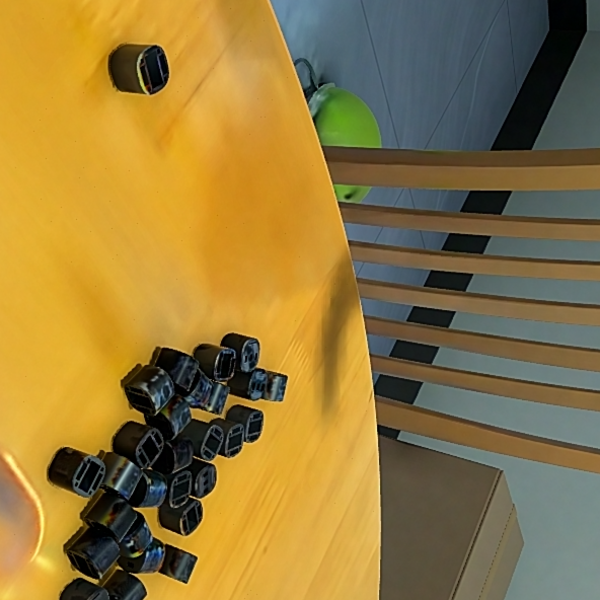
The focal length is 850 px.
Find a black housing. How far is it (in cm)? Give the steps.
Position in the image: (102, 517)
Endpoints: (93, 504), (129, 528)
Apparent span = sqrt((129 - 93)**2 + (528 - 504)**2) = 43 px
Real span ~ 1.7 cm
Distance = focal length * real span / apparent span = 850 * 1.7 / 43 = 33.6 cm
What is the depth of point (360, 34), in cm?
191.0
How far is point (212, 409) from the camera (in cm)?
36.0
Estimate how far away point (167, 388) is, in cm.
33.0
